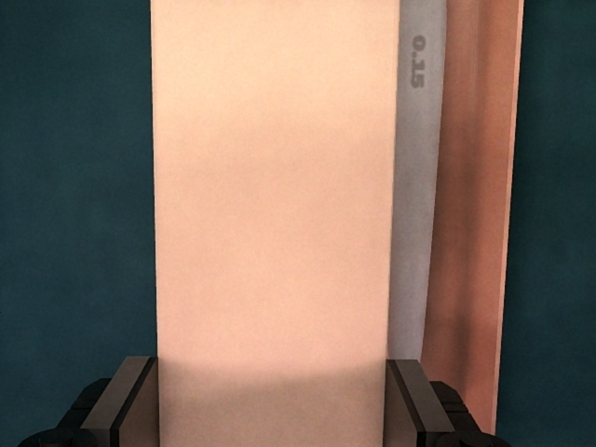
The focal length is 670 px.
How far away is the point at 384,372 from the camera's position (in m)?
0.15

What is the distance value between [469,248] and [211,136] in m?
0.09

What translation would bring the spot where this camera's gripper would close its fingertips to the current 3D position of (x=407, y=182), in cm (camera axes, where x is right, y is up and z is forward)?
(3.6, 5.2, 3.9)

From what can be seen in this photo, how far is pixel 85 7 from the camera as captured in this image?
0.613 feet

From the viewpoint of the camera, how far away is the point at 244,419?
0.489ft

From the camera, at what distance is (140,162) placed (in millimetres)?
194

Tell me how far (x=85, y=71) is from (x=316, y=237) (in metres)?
0.09

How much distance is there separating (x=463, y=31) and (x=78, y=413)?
0.14m

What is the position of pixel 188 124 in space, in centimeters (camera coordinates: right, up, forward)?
(-2.2, 2.0, 13.8)

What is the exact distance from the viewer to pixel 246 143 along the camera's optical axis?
0.14 meters

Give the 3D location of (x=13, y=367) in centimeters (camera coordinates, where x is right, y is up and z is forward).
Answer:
(-8.6, -4.4, 20.4)

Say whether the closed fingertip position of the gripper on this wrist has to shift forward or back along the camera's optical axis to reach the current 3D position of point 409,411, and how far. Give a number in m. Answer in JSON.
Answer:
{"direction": "back", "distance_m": 0.026}

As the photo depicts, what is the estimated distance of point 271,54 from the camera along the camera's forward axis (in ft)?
0.45

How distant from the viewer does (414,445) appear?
11.6cm

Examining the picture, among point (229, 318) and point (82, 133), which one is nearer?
point (229, 318)

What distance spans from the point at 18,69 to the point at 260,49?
89 millimetres

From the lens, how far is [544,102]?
19.5cm

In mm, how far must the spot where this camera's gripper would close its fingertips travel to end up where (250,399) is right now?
5

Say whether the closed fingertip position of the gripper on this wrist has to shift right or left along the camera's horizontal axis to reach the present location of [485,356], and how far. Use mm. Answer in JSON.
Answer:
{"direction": "right", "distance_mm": 58}

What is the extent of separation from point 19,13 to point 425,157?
119 millimetres

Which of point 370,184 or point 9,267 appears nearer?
point 370,184

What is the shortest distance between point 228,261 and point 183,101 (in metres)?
0.03

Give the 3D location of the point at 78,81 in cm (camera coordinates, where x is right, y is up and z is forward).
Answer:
(-6.2, 4.0, 19.0)

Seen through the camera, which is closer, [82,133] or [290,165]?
[290,165]

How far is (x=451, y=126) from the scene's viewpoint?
0.19 meters
